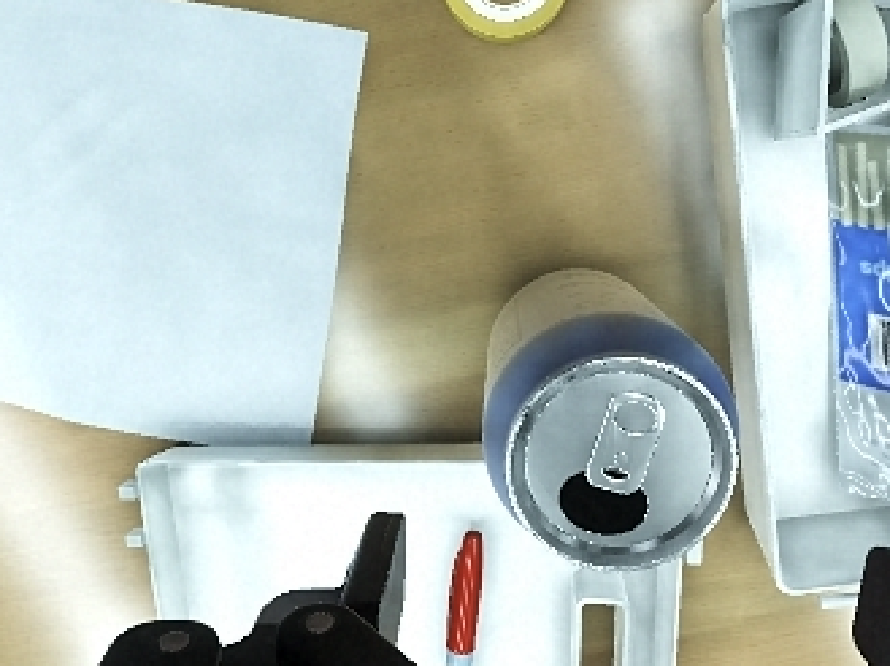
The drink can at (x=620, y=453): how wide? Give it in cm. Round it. ~6 cm.
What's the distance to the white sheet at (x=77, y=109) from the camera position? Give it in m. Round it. ~0.28 m.
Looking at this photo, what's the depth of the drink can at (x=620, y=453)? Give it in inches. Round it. ~7 in.
